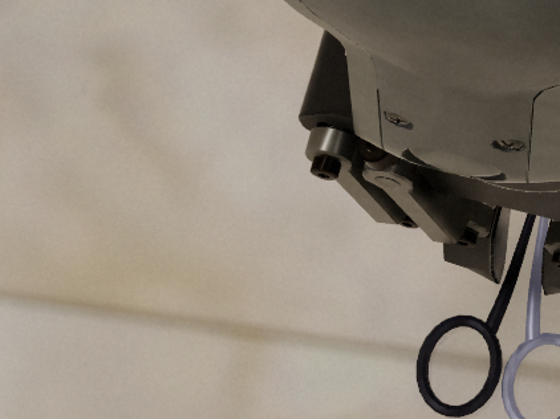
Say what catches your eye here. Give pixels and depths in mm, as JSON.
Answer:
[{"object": "scissors", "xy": [425, 352], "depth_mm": 689}]

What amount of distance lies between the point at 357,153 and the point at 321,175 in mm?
10

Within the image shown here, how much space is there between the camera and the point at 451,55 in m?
0.398

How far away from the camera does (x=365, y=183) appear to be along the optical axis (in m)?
0.599

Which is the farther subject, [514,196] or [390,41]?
[514,196]

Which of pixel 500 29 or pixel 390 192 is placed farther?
pixel 390 192

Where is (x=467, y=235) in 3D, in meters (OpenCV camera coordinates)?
(0.041, 0.006, 0.628)

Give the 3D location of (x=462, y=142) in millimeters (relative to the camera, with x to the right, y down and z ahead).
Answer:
(27, -10, 432)

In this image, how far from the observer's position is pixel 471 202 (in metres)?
0.625

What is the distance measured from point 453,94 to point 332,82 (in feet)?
0.560

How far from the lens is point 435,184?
0.607m

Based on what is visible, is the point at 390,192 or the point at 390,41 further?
the point at 390,192

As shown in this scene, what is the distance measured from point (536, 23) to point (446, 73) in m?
0.028

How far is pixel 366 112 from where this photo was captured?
0.437m

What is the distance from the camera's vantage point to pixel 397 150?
446mm

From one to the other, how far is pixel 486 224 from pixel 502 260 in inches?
2.24

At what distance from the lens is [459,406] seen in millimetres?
684

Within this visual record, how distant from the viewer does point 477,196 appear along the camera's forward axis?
23.88 inches
